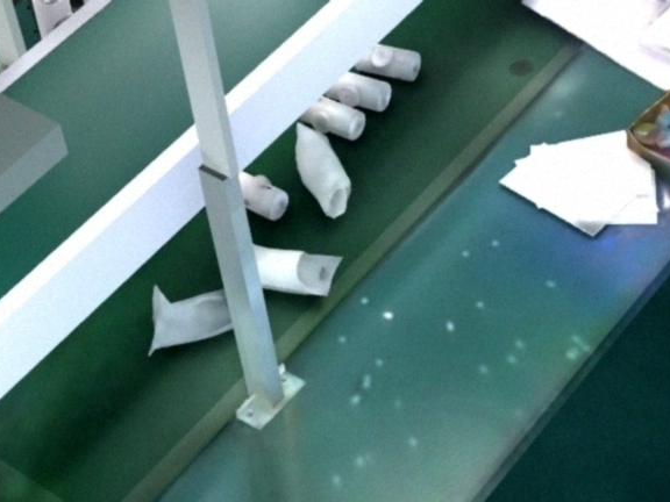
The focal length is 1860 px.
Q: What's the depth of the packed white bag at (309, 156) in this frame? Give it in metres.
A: 2.65
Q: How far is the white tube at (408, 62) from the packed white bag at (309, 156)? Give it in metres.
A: 0.26
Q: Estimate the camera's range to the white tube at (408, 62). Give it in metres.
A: 2.80
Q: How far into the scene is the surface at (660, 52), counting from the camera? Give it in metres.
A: 2.79
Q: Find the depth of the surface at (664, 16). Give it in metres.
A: 2.82
